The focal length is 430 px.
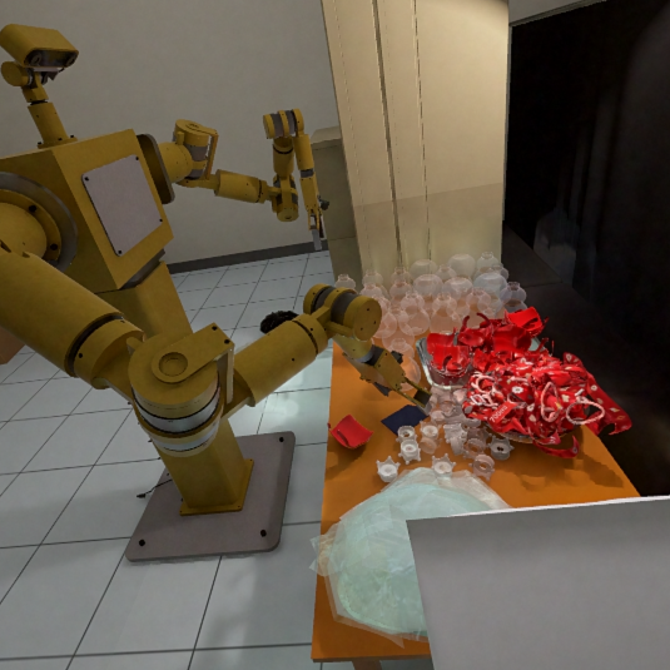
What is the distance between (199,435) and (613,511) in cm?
34.7

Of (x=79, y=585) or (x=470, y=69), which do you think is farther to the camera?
(x=470, y=69)

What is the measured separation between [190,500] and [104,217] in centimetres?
83.7

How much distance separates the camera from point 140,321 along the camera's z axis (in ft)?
3.12

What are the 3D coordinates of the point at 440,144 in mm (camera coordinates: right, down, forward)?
(337, -608, 1389)

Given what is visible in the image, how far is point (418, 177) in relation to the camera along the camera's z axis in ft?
4.73

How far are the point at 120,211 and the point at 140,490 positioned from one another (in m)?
0.97

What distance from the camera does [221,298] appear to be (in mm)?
2689

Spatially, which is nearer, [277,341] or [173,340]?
[173,340]

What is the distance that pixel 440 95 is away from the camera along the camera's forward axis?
1319 mm

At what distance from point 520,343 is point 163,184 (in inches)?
39.36

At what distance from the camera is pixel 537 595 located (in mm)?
257

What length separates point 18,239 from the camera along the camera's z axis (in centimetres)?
60.9

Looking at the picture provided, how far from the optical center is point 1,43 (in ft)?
2.29

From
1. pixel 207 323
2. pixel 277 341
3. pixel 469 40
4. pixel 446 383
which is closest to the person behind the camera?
pixel 277 341

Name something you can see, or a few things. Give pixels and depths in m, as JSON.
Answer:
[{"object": "translucent plastic bag", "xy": [378, 597], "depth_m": 0.665}, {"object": "red printed fabric", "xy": [495, 403], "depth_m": 0.939}]

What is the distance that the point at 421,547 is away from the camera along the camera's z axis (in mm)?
271

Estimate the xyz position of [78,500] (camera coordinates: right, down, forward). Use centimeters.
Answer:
(-85.7, 55.3, 143.6)
